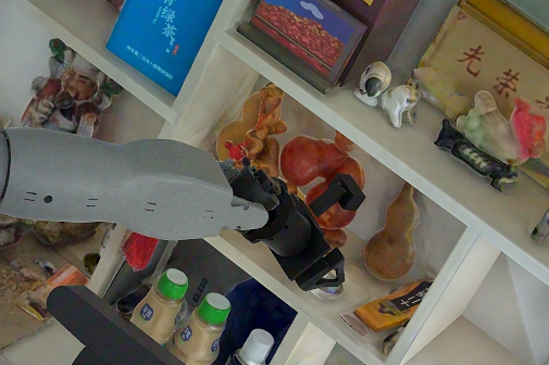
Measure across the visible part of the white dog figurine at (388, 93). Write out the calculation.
Real size: about 8.7 cm
Edges: (362, 74), (417, 116)
Size in the image = sqrt((417 - 362)^2 + (116 - 74)^2) = 69 px
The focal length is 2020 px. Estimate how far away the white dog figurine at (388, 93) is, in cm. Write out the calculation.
Depth = focal length * real size / size in the image = 2020 * 8.7 / 69 = 254.7 cm
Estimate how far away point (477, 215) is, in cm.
242.4
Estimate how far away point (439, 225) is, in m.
2.687
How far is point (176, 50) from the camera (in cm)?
260.4
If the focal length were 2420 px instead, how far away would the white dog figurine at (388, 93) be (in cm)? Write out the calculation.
Depth = focal length * real size / size in the image = 2420 * 8.7 / 69 = 305.1 cm
